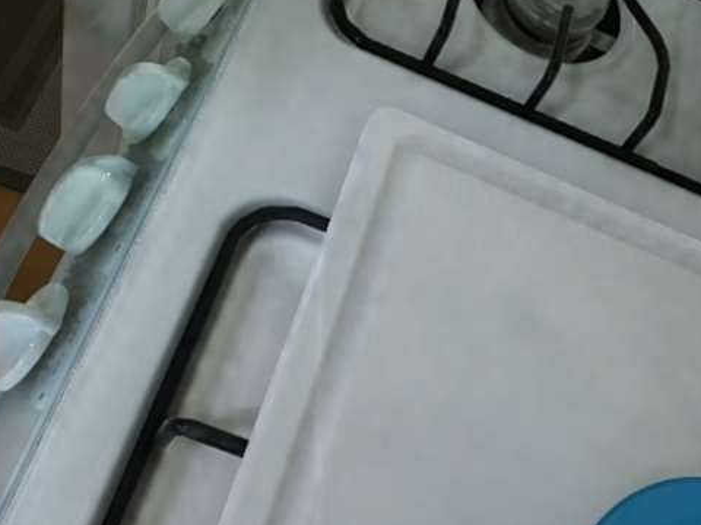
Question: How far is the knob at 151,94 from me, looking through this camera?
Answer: 0.467 m

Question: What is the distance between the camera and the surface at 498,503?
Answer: 0.331 m

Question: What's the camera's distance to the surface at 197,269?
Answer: 0.385 m

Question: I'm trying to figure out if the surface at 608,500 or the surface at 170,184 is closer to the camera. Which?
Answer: The surface at 608,500

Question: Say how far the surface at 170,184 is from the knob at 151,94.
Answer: 0.083 m

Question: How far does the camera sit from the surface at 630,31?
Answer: 0.550 m

